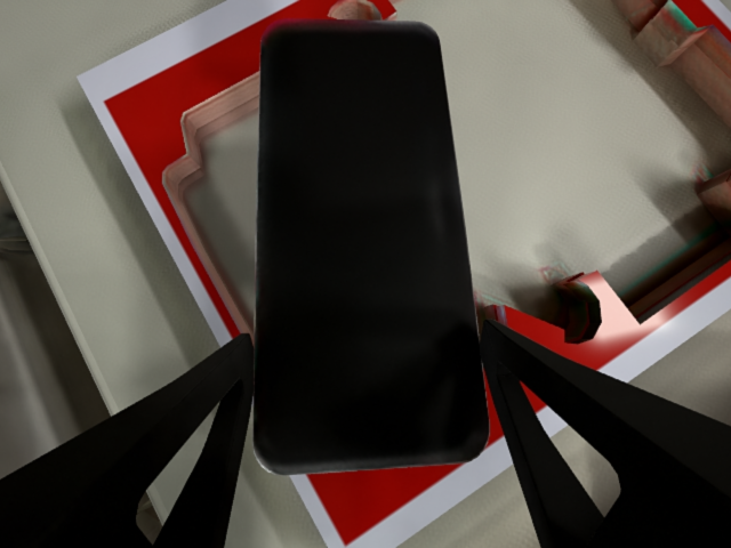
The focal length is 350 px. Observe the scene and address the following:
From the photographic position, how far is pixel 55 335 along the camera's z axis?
0.32m

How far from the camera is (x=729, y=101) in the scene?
0.21 metres

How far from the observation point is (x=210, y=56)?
0.20 metres

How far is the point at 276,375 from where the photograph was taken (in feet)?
0.38

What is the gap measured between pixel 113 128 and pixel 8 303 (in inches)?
8.33

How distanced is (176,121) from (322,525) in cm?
22.2

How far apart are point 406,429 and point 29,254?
1.387ft

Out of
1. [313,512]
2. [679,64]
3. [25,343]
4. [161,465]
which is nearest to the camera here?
[161,465]

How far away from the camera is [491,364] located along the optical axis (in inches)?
4.35

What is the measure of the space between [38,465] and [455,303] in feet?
0.36

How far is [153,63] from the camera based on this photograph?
0.674 feet

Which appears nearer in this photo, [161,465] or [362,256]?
[161,465]

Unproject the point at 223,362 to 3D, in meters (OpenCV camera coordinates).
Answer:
(-0.038, 0.023, 0.092)

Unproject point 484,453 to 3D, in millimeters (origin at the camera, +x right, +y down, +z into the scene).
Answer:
(56, 84, 162)

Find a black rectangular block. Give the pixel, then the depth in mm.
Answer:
(385,397), 117 mm

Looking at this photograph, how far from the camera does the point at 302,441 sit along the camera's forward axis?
0.11 meters

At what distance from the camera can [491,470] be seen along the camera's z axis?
0.16 m

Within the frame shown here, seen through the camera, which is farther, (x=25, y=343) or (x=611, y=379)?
(x=25, y=343)
